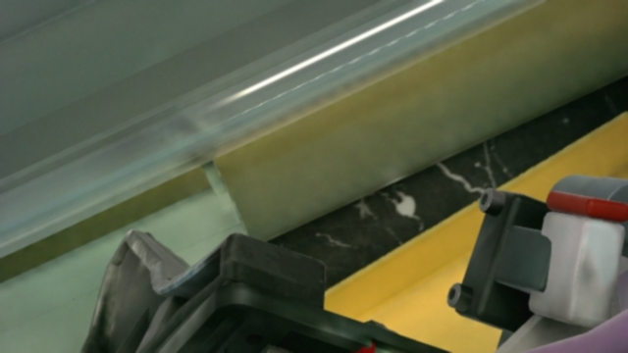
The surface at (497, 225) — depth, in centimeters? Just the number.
44.3
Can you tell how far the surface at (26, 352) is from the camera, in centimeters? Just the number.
64.2
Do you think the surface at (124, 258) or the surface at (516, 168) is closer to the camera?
surface at (124, 258)
